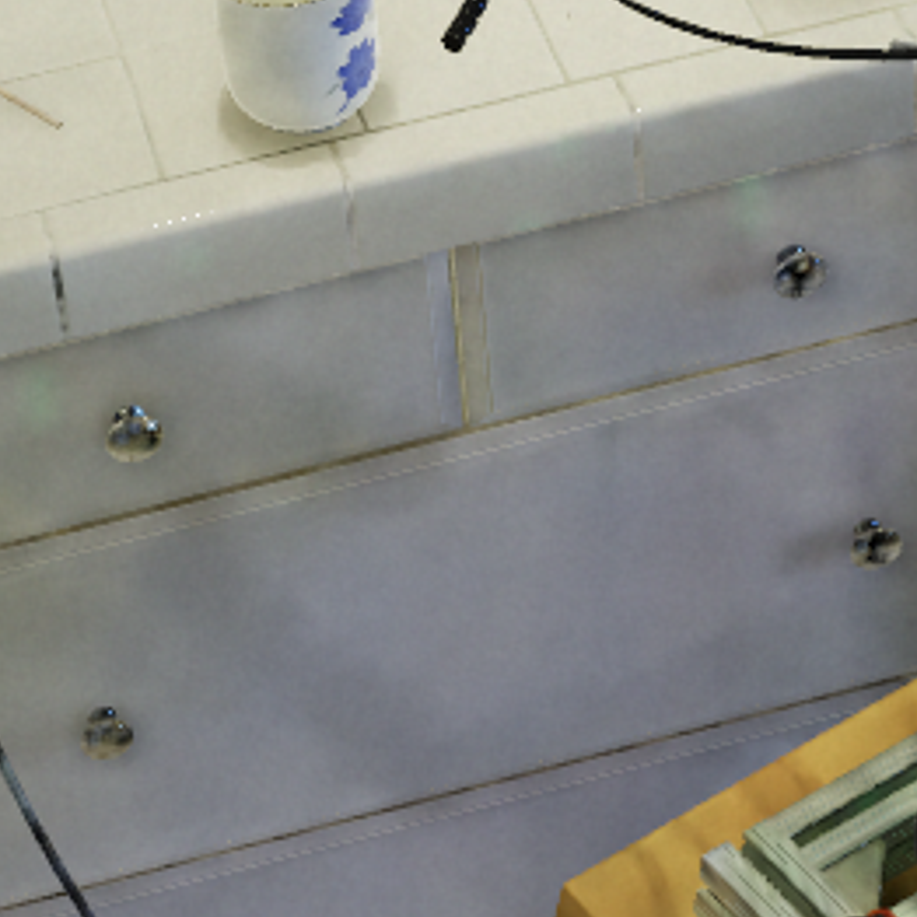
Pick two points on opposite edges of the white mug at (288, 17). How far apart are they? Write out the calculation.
Physical size ≈ 8.3 cm
Edges: (217, 32), (373, 0)
Apparent size = √((373 - 217)² + (32 - 0)²) = 159 px
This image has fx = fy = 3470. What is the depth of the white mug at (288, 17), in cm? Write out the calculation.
Distance = focal length · physical size / apparent size = 3470 · 8.3 / 159 = 181.1 cm
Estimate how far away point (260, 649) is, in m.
2.042
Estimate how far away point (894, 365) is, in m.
2.007
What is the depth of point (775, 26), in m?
1.868
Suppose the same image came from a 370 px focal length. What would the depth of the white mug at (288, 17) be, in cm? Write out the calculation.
Distance = focal length · physical size / apparent size = 370 · 8.3 / 159 = 19.3 cm
